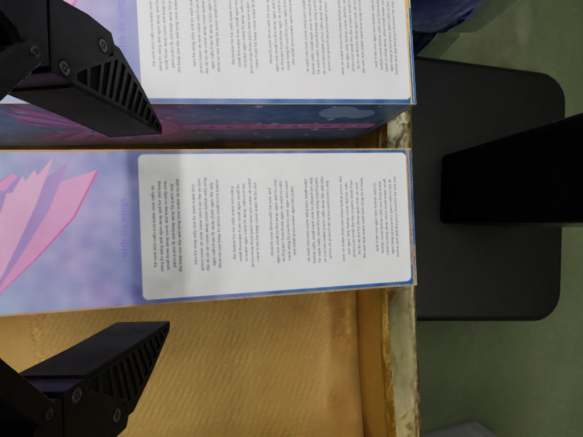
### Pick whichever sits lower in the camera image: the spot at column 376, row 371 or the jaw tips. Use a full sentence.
In the camera image, the spot at column 376, row 371 appears lower than the jaw tips.

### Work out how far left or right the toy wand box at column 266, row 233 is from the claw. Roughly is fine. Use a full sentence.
The left/right gap between the gripper fingers and the toy wand box at column 266, row 233 measures 6 cm right.

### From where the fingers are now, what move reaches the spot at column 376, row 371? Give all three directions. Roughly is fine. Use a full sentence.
For the tool tip to get to the spot at column 376, row 371, move it 13 cm right, 11 cm down and 10 cm forward.

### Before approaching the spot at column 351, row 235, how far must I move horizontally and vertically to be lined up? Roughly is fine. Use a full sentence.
Pointing the fingers straight at the spot at column 351, row 235 calls for a shift of 11 cm right and 0 cm down.

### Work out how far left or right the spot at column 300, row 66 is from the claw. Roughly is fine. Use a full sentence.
Compared with the fingertips, the spot at column 300, row 66 sits off to the side by 8 cm right.

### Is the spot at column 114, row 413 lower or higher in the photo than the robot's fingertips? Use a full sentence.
In the photo, the spot at column 114, row 413 appears lower than the robot's fingertips.

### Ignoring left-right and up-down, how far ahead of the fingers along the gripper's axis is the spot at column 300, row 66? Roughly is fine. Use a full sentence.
In the gripper's forward direction, the gap from the tips to the spot at column 300, row 66 measures 2 cm.

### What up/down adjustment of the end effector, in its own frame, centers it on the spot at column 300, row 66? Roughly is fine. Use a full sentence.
For the arm to point straight at the spot at column 300, row 66, its up/down shift in the gripper's own frame is 9 cm up.

